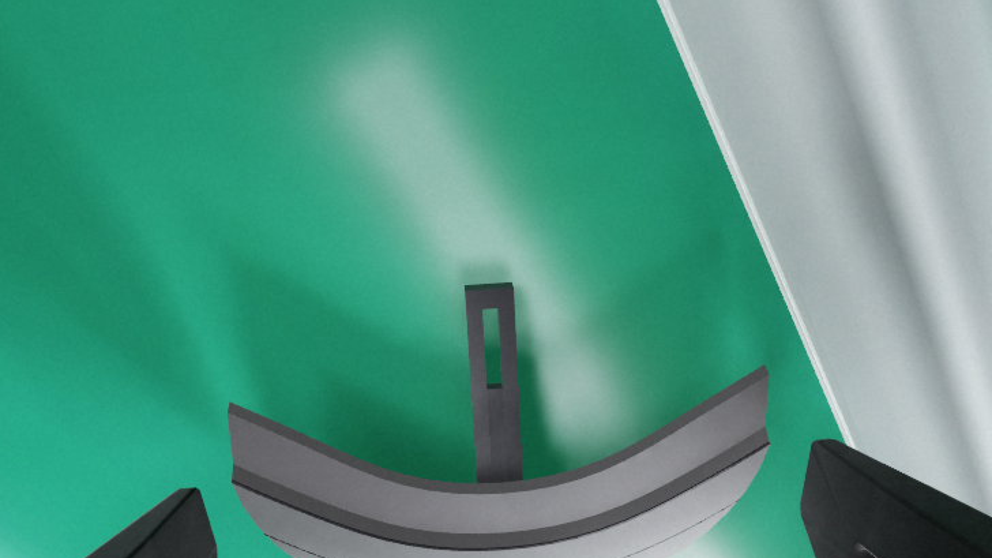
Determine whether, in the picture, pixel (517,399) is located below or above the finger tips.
Above.
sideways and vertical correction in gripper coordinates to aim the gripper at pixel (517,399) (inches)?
0.1 in to the right; 0.4 in up.
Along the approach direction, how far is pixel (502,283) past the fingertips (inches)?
0.7 in.
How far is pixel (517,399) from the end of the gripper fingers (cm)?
1.5 cm.
